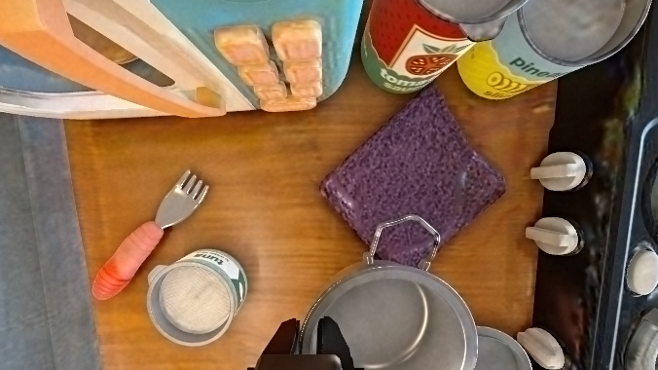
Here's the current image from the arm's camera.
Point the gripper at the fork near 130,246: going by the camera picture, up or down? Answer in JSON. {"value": "up"}
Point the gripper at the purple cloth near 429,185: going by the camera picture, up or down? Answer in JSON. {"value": "up"}
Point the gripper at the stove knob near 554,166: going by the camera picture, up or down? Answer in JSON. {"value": "up"}
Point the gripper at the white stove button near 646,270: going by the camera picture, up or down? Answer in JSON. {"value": "up"}
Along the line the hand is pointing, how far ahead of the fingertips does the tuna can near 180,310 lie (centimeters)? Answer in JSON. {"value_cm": 3.1}
